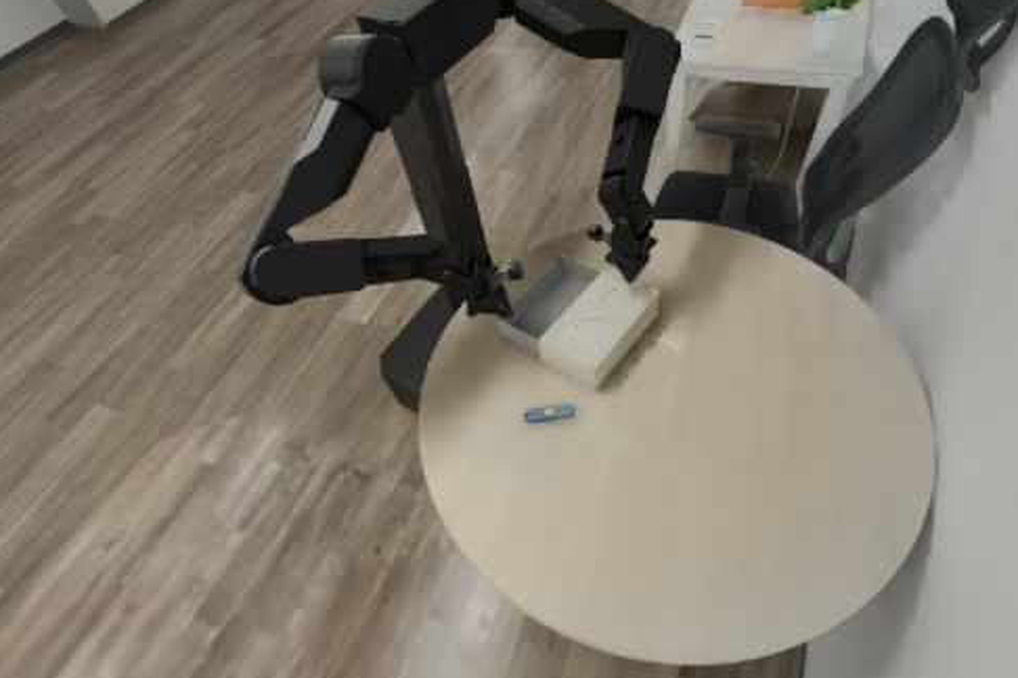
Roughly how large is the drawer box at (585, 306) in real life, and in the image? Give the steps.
Actual size ≈ 26.0 cm
Edges: (543, 359), (614, 270)
Apparent size = √((614 - 543)² + (359 - 270)²) = 114 px
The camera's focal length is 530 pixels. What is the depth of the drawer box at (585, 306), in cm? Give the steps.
Depth = focal length · actual size / apparent size = 530 · 26.0 / 114 = 120.9 cm
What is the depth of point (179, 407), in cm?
214.7
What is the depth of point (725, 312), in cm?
118.7
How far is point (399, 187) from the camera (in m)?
2.81
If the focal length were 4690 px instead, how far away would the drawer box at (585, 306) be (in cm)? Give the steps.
Depth = focal length · actual size / apparent size = 4690 · 26.0 / 114 = 1069.6 cm
